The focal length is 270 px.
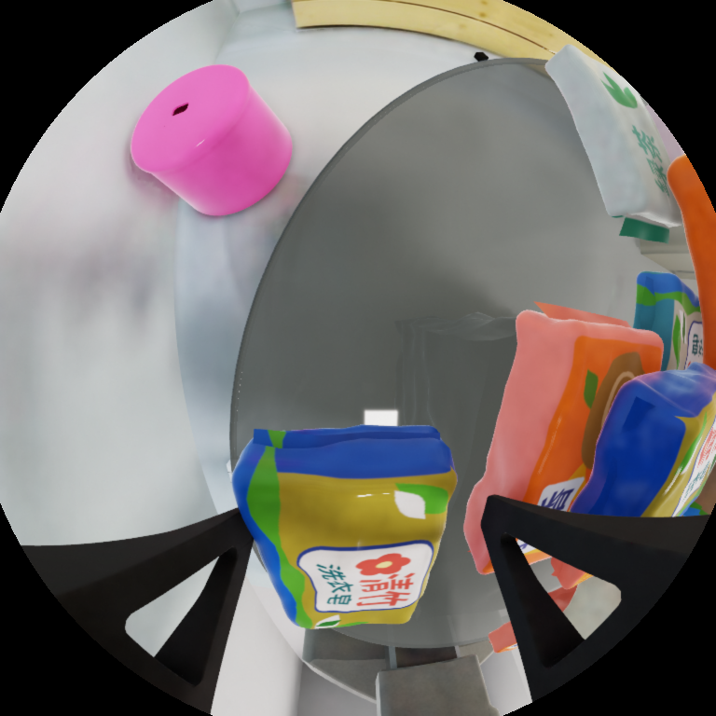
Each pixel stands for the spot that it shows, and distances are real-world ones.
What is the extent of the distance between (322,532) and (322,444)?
2.8cm

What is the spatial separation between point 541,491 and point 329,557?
2.79 inches

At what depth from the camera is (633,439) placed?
43 millimetres

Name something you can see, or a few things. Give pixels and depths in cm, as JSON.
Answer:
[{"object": "pink plastic stool", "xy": [215, 150], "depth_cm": 25.7}, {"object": "blue yellow soap packet", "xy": [354, 552], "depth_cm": 6.7}, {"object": "white green soap packet", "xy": [617, 210], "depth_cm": 6.4}]

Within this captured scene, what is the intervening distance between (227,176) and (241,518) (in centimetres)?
46.3

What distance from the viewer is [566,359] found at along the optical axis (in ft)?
0.183

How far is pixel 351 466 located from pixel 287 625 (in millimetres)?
1563

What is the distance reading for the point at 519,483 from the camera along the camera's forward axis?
67 millimetres

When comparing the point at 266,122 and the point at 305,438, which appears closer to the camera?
the point at 305,438

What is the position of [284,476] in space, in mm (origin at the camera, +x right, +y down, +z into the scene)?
(-19, 32, 64)

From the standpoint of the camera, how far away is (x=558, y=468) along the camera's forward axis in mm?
62

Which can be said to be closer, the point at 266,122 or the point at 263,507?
the point at 263,507

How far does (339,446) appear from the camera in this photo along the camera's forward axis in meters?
0.076

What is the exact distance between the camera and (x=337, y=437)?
0.080m

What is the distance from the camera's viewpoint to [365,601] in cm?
7.9

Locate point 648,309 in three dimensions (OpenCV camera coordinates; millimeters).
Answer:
(137, -23, 70)

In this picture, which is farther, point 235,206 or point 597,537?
point 235,206

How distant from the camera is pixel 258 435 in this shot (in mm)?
80
